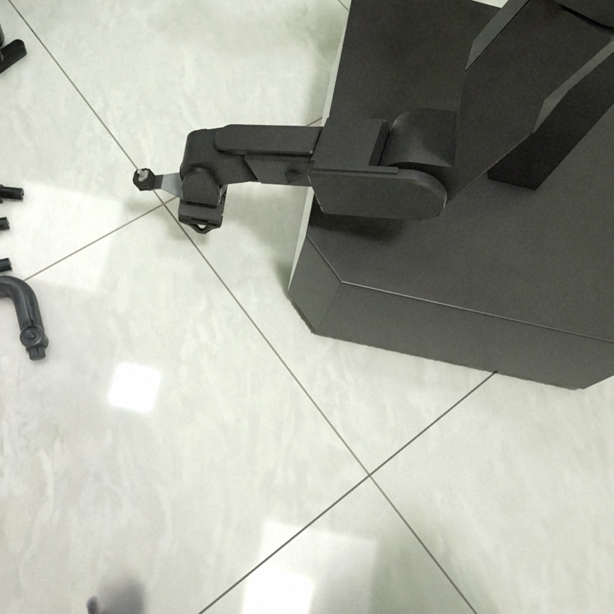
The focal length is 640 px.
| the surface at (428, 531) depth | 40.2 inches |
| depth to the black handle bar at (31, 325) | 39.9 inches |
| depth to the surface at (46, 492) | 37.7 inches |
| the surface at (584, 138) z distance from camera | 41.9 inches |
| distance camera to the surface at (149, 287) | 43.4 inches |
